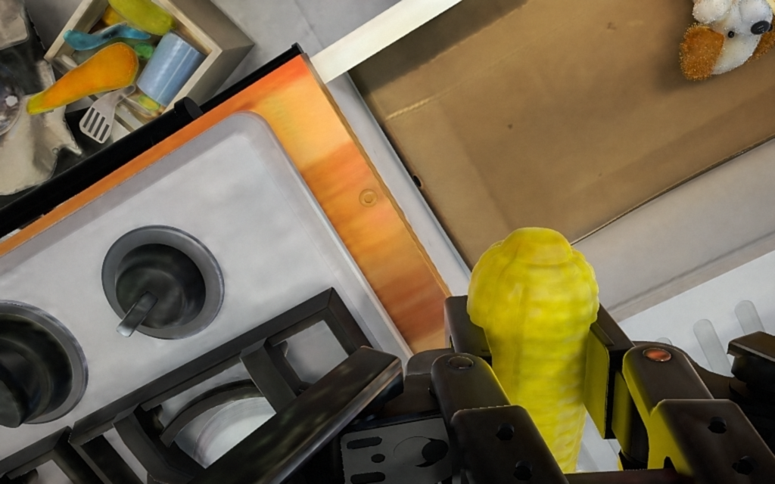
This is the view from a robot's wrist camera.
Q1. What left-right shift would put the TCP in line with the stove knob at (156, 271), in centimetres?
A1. 12.5 cm left

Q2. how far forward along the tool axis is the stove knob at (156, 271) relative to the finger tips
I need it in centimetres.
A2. 6.2 cm

